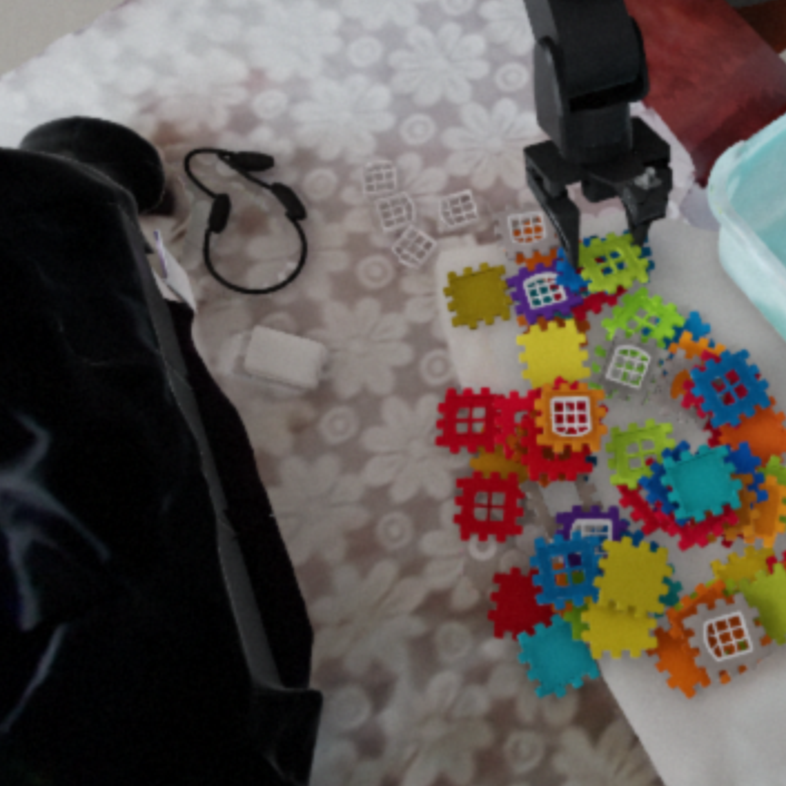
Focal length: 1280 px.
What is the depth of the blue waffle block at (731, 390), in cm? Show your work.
True size ~ 5.5 cm
Opposite edges: (712, 358), (748, 418)
Size in the image = sqrt((748 - 712)**2 + (418 - 358)**2) = 70 px
Depth = focal length * true size / size in the image = 1280 * 5.5 / 70 = 100.6 cm
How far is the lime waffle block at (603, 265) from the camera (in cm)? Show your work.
True size ~ 5.5 cm
Opposite edges: (581, 273), (641, 253)
Size in the image = sqrt((641 - 581)**2 + (273 - 253)**2) = 63 px
Depth = focal length * true size / size in the image = 1280 * 5.5 / 63 = 111.7 cm
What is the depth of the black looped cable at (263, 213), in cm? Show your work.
True size ~ 8.4 cm
Opposite edges: (209, 226), (304, 205)
Size in the image = sqrt((304 - 209)**2 + (226 - 205)**2) = 97 px
Depth = focal length * true size / size in the image = 1280 * 8.4 / 97 = 110.8 cm
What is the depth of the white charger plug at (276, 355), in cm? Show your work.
True size ~ 6.5 cm
Opposite edges: (247, 347), (320, 367)
Size in the image = sqrt((320 - 247)**2 + (367 - 347)**2) = 76 px
Depth = focal length * true size / size in the image = 1280 * 6.5 / 76 = 109.5 cm
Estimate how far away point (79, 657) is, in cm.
77.1
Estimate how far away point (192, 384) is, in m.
0.968
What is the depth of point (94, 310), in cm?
90.2
